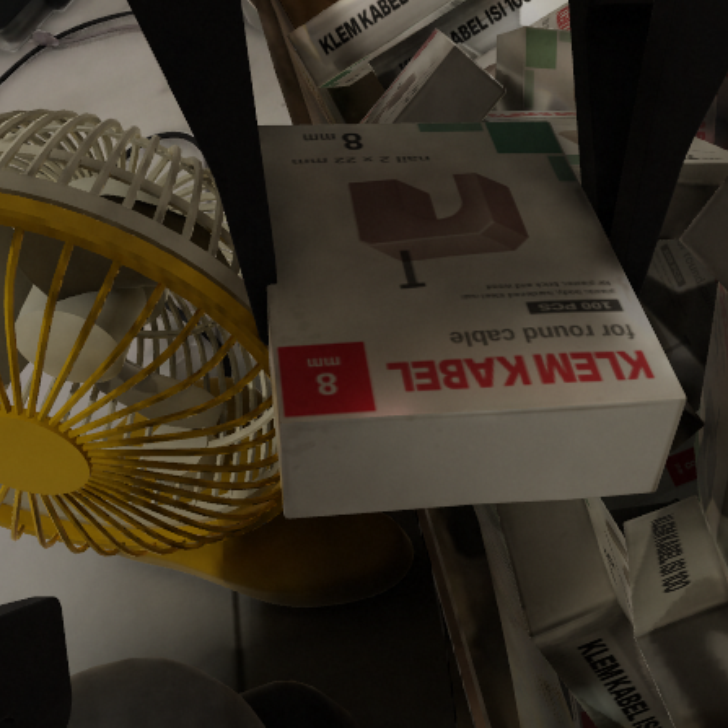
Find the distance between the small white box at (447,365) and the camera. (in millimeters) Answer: The small white box at (447,365) sits about 171 millimetres away.
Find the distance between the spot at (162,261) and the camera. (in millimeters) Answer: The spot at (162,261) sits about 372 millimetres away.
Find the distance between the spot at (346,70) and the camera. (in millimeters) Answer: The spot at (346,70) sits about 442 millimetres away.
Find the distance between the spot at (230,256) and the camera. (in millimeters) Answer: The spot at (230,256) sits about 516 millimetres away.
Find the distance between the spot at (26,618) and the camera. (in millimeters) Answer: The spot at (26,618) sits about 106 millimetres away.
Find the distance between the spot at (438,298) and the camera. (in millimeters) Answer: The spot at (438,298) sits about 184 millimetres away.
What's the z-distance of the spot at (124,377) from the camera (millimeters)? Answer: Around 519 millimetres.
